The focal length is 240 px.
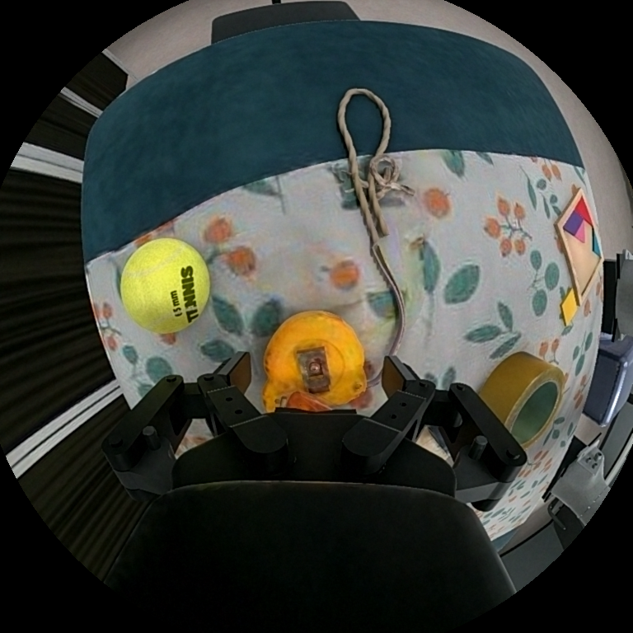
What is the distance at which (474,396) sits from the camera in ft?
0.276

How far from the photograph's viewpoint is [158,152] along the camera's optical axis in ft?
0.491

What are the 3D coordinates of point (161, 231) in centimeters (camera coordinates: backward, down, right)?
(-16.5, -7.4, -13.6)

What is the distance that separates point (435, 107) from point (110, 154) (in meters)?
0.346

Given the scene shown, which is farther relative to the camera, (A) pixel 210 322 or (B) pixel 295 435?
(A) pixel 210 322

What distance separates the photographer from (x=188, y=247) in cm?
13.4

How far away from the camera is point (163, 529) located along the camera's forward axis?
0.052ft

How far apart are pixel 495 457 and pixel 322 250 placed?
16.0 cm

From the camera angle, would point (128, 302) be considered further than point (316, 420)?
Yes

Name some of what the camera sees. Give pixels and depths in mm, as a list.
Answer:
- colorful tangram puzzle board (566,240): 151 mm
- beige rope (368,218): 159 mm
- yellow green tennis ball (163,291): 115 mm
- yellow block (567,307): 169 mm

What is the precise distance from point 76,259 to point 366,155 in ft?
1.958

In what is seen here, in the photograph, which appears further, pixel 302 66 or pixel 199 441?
pixel 199 441

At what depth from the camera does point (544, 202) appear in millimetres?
151

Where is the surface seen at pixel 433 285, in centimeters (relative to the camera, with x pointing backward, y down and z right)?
(-17.3, -2.5, 9.5)

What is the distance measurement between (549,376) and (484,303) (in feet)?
0.334

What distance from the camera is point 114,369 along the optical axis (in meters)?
0.194

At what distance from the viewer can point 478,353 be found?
0.606 ft

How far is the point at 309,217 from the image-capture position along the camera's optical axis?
16.4cm
